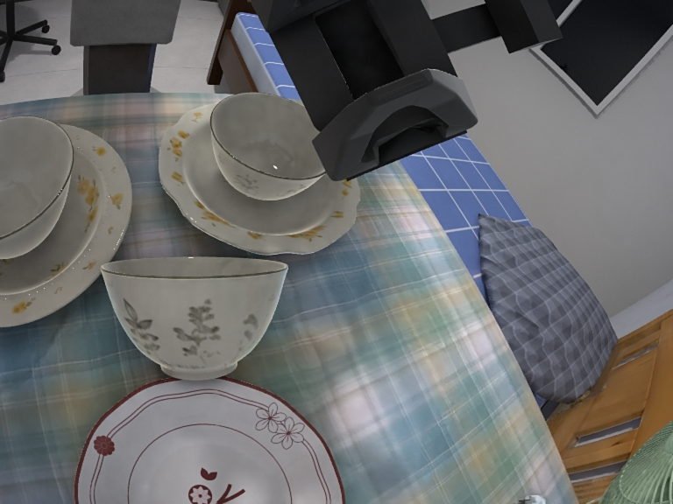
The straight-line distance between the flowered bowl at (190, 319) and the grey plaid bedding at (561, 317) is 102 cm.
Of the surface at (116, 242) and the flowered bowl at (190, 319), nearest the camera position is the flowered bowl at (190, 319).
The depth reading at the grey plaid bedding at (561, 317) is 86 cm.
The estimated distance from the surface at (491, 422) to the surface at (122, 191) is 45 cm.
